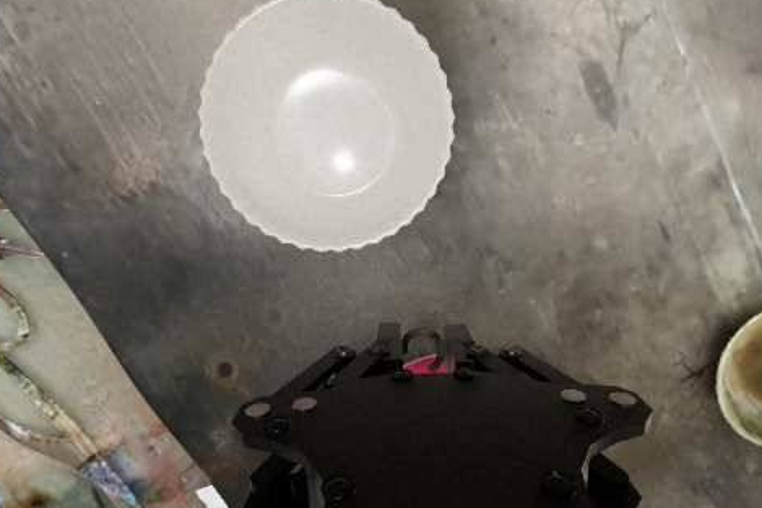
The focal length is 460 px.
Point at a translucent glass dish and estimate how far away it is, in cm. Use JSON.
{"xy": [307, 135], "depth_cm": 19.4}
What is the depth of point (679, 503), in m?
0.24
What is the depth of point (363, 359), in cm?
13.4
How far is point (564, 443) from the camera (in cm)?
8.6
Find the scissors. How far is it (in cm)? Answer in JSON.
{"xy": [101, 473], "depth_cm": 31.2}
